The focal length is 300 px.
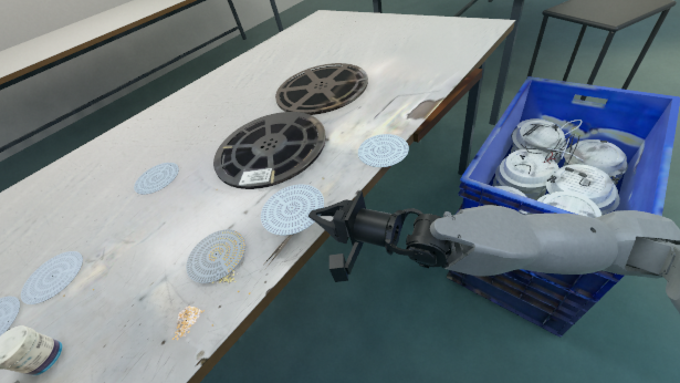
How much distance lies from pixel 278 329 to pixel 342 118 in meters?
0.960

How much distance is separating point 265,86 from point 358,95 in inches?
15.52

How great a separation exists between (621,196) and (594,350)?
0.547 metres

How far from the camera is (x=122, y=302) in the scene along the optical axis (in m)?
0.598

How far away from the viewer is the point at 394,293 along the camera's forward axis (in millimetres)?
1326

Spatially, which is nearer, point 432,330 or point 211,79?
point 432,330

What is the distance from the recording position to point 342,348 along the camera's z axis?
121.6 cm

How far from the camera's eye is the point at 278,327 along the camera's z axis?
52.06 inches

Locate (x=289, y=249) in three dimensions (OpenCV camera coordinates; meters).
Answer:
(-0.103, 0.117, 0.610)

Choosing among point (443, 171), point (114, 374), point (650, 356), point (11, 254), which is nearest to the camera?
point (114, 374)

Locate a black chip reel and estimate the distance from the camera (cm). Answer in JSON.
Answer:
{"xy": [255, 149], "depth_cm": 84.8}

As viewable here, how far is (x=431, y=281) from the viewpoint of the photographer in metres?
1.332

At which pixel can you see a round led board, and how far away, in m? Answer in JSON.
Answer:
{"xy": [201, 269], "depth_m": 0.612}

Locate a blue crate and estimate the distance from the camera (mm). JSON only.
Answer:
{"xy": [515, 292], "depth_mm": 1099}

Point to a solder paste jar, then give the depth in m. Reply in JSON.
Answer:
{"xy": [41, 351], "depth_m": 0.515}

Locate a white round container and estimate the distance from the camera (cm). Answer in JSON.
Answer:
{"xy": [594, 200], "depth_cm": 88.7}

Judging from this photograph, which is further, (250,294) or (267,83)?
(267,83)

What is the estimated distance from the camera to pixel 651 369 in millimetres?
995

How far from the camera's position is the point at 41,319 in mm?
607

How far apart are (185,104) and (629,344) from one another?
1.836 meters

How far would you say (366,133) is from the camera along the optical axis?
2.707ft

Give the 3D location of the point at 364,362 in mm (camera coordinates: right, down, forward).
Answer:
(95, 660, 1166)
